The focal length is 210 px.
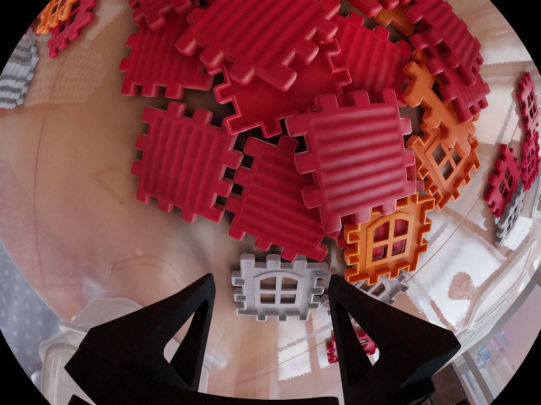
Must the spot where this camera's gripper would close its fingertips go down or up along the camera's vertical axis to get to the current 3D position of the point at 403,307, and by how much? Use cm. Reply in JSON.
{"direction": "down", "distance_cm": 4.2}

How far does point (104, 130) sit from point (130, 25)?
0.208 ft

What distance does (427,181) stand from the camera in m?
0.091

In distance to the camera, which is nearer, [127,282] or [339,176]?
[339,176]

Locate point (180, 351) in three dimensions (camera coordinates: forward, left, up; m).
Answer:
(0.075, 0.044, -0.072)

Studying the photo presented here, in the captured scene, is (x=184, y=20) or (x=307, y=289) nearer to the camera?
(x=184, y=20)

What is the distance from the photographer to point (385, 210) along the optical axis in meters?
0.080

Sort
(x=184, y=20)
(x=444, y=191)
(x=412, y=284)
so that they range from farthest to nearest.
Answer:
(x=412, y=284)
(x=444, y=191)
(x=184, y=20)

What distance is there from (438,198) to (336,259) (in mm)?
73

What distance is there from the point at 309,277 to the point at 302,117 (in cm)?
8.8

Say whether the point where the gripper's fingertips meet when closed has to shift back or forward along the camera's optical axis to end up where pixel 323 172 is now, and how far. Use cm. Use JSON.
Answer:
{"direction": "back", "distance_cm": 3.6}

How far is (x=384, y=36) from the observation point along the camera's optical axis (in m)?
0.063

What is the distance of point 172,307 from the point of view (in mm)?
63

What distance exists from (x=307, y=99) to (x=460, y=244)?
0.158 meters

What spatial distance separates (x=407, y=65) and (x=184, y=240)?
147 mm

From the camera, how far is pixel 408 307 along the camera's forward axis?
0.431 feet

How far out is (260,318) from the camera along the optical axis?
0.406ft

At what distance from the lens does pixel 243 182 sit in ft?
0.292

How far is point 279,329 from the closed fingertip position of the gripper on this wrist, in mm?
57

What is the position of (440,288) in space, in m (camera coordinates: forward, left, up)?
(0.126, -0.149, -0.076)

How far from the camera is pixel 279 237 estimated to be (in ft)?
0.314

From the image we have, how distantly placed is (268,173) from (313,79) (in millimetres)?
44

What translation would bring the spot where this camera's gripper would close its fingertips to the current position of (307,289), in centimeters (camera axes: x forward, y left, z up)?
(0.7, -2.2, -0.7)

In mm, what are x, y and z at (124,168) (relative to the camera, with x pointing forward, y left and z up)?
(94, 81, 19)

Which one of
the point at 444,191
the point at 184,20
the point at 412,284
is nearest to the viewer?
the point at 184,20

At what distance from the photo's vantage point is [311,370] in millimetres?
167

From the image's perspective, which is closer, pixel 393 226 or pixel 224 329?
pixel 393 226
